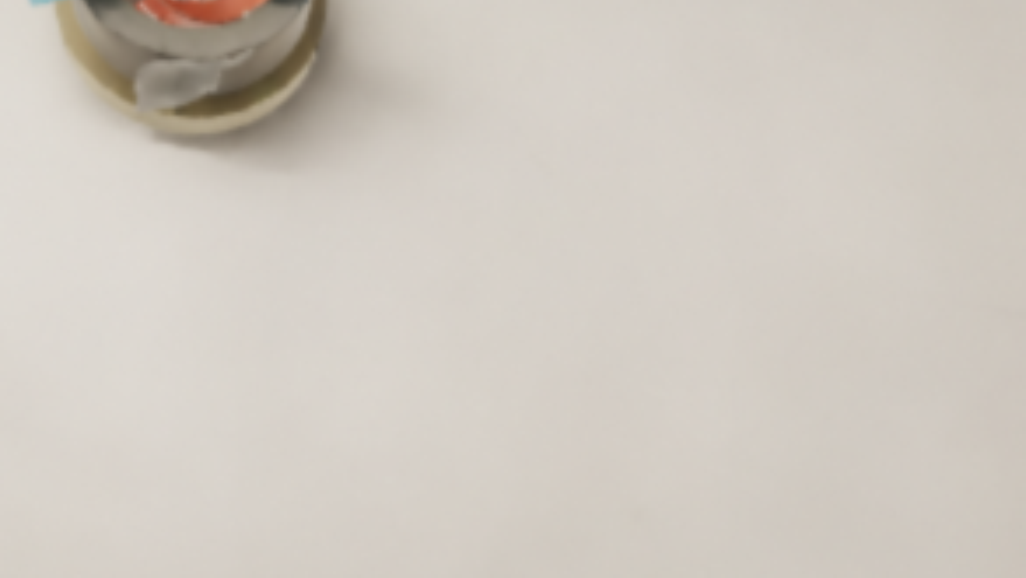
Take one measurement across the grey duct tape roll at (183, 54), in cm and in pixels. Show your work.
Real span ≈ 7.8 cm
Edges: (98, 49), (290, 49)
Span in the image = 290 - 98 = 192 px
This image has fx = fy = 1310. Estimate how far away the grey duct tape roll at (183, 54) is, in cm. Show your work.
Depth = focal length × real span / span in the image = 1310 × 7.8 / 192 = 53.2 cm
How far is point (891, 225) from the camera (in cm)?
64.1
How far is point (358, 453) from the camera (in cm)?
56.2
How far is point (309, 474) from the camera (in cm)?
55.5
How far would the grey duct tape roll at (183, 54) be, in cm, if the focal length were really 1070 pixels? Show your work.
Depth = focal length × real span / span in the image = 1070 × 7.8 / 192 = 43.5 cm
